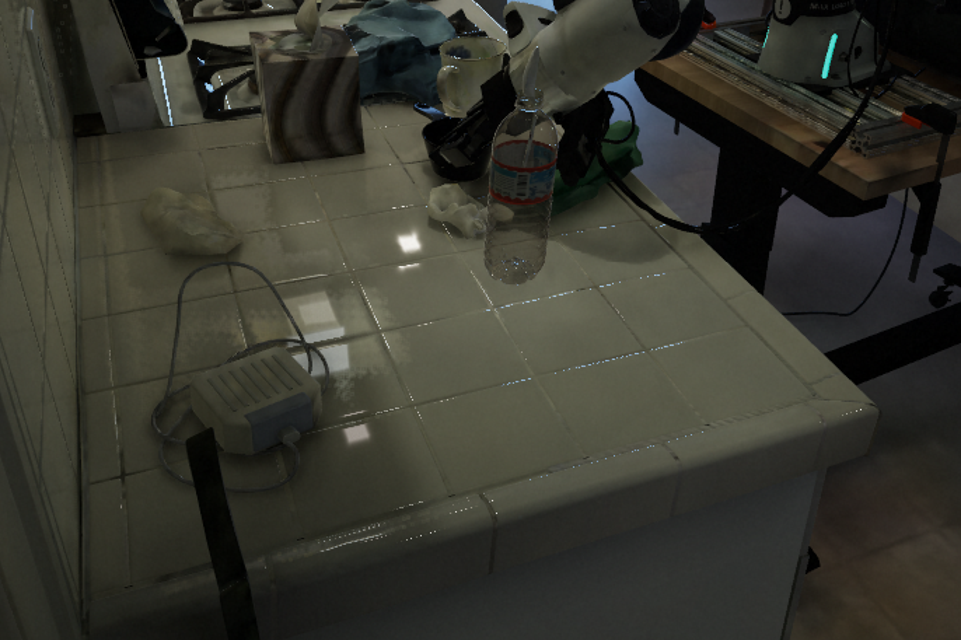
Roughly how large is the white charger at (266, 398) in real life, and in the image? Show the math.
Physical size ≈ 8.9 cm
Opposite edges: (203, 422), (315, 380)
Size in the image = √((315 - 203)² + (422 - 380)²) = 120 px
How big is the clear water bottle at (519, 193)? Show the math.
Physical size ≈ 19.1 cm
Opposite edges: (509, 284), (530, 96)
Size in the image = √((530 - 509)² + (284 - 96)²) = 189 px
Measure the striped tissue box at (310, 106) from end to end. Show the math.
Physical size ≈ 15.8 cm
Opposite edges: (302, 32), (316, 159)
Size in the image = √((316 - 302)² + (159 - 32)²) = 128 px
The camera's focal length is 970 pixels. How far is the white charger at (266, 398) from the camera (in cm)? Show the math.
Depth = focal length × physical size / size in the image = 970 × 8.9 / 120 = 71.9 cm
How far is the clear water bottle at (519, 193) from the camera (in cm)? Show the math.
Depth = focal length × physical size / size in the image = 970 × 19.1 / 189 = 98.0 cm
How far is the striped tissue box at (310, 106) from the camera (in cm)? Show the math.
Depth = focal length × physical size / size in the image = 970 × 15.8 / 128 = 119.7 cm
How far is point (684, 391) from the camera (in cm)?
85.2
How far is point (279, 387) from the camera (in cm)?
77.0
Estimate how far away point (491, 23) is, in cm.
167.8
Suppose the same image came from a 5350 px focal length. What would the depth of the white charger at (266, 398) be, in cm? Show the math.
Depth = focal length × physical size / size in the image = 5350 × 8.9 / 120 = 396.8 cm
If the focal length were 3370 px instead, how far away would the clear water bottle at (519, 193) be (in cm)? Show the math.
Depth = focal length × physical size / size in the image = 3370 × 19.1 / 189 = 340.6 cm
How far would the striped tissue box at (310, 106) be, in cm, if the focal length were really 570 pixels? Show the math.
Depth = focal length × physical size / size in the image = 570 × 15.8 / 128 = 70.4 cm
